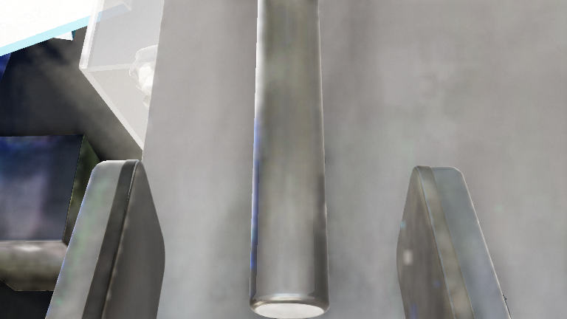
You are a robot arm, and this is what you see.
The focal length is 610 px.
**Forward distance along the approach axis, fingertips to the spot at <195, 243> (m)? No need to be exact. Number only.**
0.02

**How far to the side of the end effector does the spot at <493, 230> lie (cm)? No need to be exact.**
right: 4

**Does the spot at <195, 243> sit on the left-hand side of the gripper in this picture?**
yes

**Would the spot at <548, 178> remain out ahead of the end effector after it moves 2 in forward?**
no

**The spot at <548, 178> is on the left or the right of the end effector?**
right

